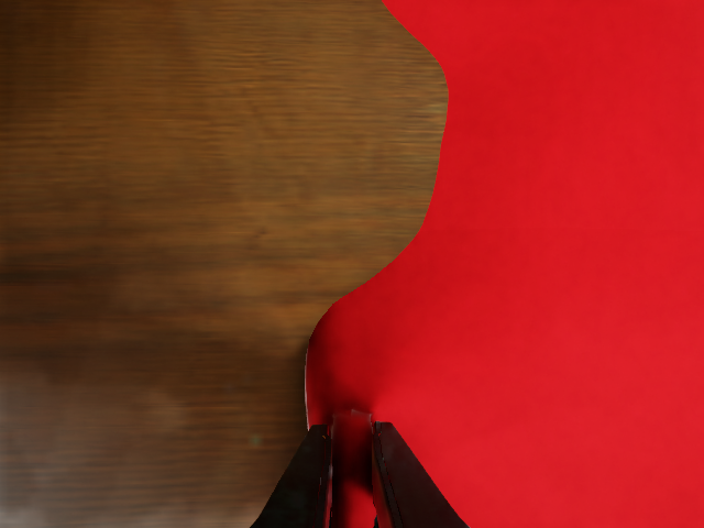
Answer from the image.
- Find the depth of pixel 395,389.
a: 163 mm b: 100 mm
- b
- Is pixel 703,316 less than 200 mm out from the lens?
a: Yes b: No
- a
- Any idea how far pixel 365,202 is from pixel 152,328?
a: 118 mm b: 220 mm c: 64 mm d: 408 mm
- c
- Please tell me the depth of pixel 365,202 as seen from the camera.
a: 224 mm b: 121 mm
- b
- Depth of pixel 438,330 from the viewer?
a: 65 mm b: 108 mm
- b
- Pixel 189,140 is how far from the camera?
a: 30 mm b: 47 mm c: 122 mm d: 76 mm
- c
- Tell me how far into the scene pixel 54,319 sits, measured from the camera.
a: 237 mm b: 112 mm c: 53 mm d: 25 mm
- b
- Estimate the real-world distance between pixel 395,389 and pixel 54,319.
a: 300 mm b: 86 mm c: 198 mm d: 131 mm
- b
